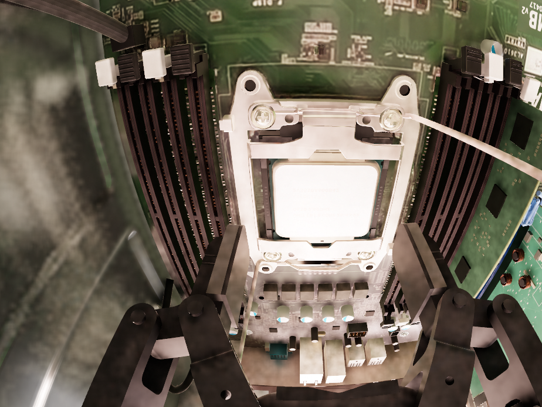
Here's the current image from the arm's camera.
Measured in 3D, the distance from the cpu seen at <344, 188> to the surface at <123, 80> is 9.1 centimeters.
Measured from the camera, the surface at <349, 226> is 11.8 centimeters away.
The camera sees the surface at <513, 261> at a depth of 11.4 centimeters.
From where the picture was taken, the surface at <496, 200> is about 9.1 centimeters away.
The cpu seen at <344, 188> sits 10.7 centimeters from the camera.
